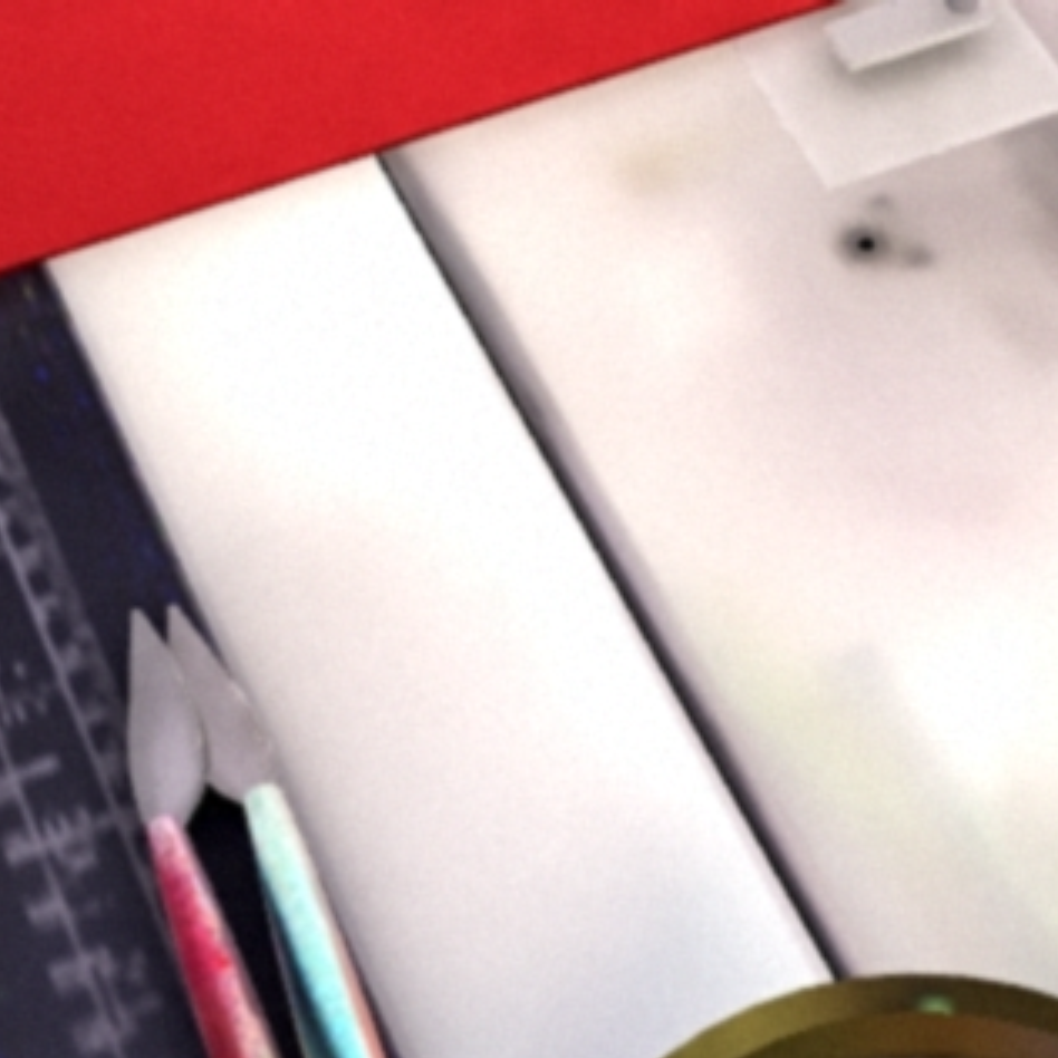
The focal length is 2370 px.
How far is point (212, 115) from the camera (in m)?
0.408
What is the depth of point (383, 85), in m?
0.412
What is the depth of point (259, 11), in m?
0.420
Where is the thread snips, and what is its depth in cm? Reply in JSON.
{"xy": [182, 718], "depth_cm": 34.4}
